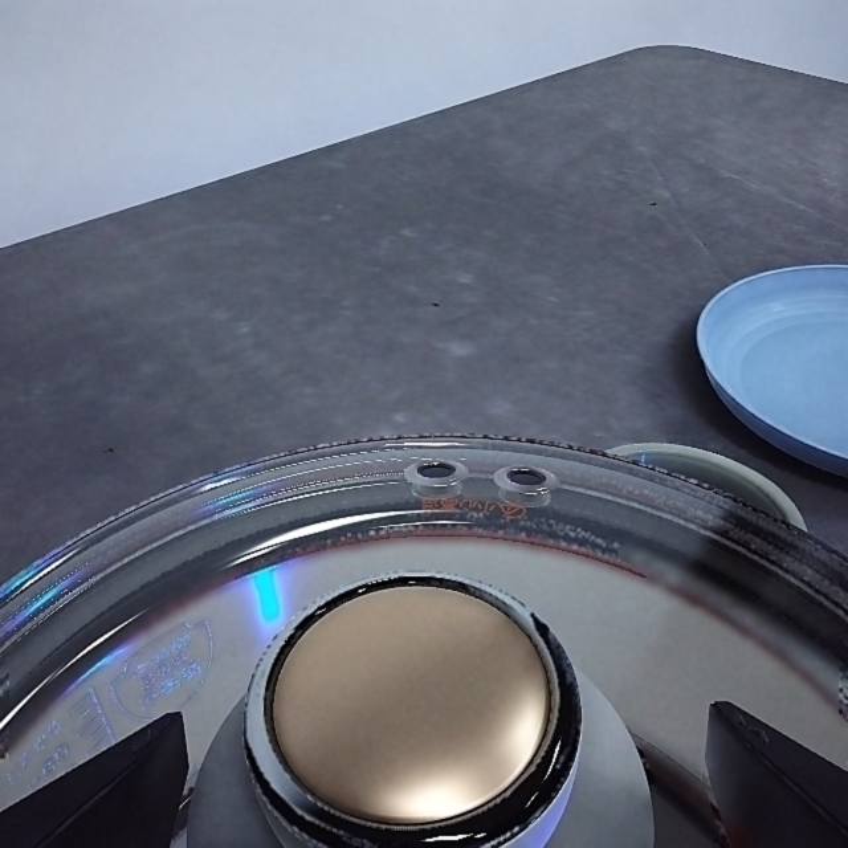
how far ahead along the gripper direction is the surface at (579,382)
No need to be exact. About 15in.
how far do the fingers have to go forward to get to the surface at (28,440)
No need to be exact. About 13in.
If you want to line up with the surface at (579,382), is it a left or a right move? Right.
